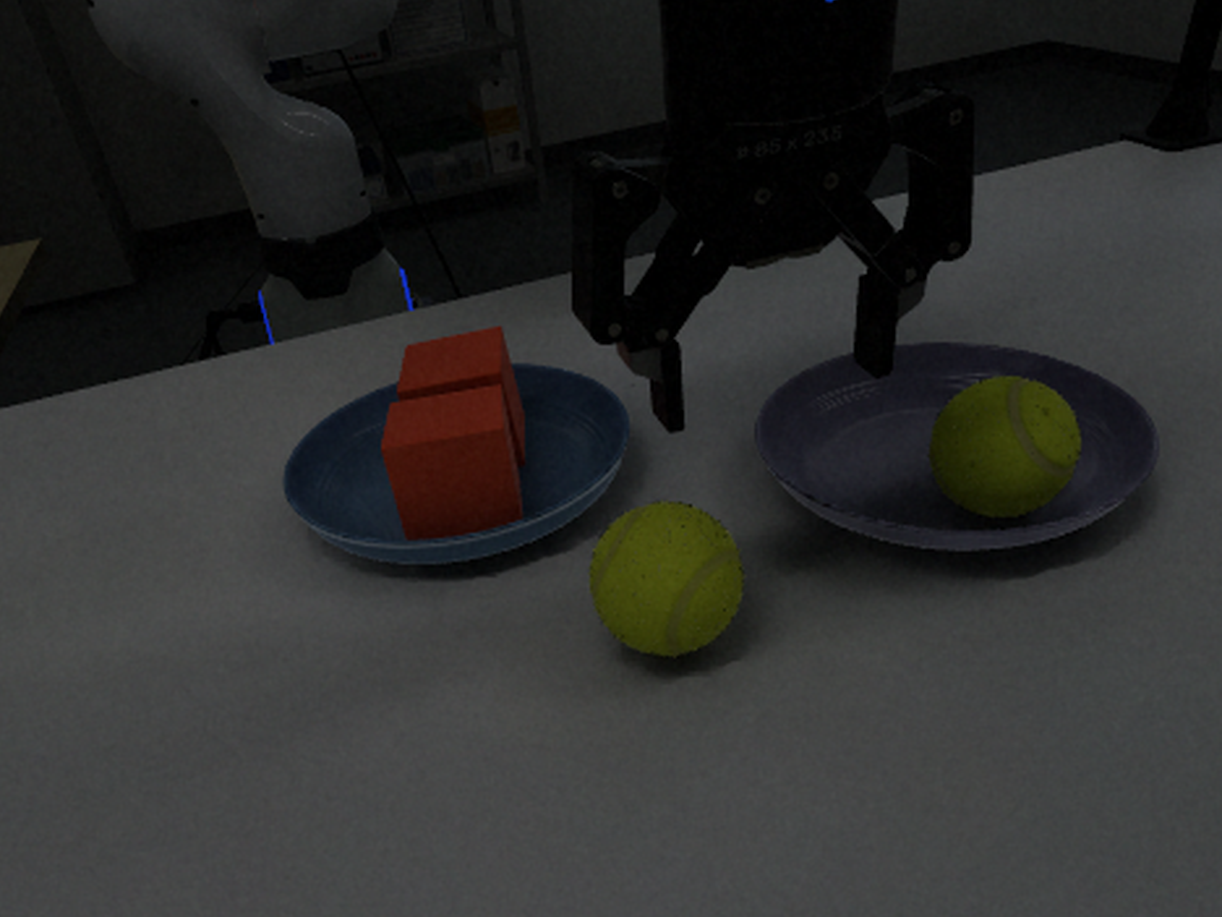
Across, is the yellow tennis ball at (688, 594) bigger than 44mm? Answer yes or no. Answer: Yes
